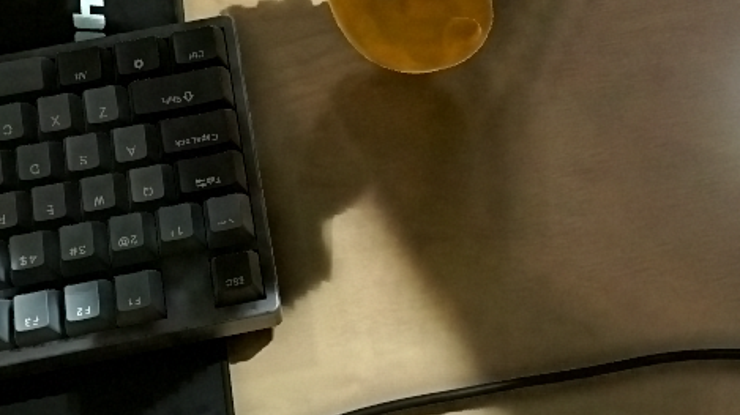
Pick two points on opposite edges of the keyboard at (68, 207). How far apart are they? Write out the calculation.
Actual size ≈ 13.0 cm
Edges: (39, 47), (96, 362)
Apparent size = √((96 - 39)² + (362 - 47)²) = 320 px
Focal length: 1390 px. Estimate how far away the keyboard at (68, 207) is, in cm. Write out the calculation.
Distance from the camera = focal length · actual size / apparent size = 1390 · 13.0 / 320 = 56.5 cm
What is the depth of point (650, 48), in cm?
60.6
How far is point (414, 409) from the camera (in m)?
0.544
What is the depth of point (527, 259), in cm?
56.8
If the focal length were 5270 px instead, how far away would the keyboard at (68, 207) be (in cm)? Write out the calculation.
Distance from the camera = focal length · actual size / apparent size = 5270 · 13.0 / 320 = 214.1 cm
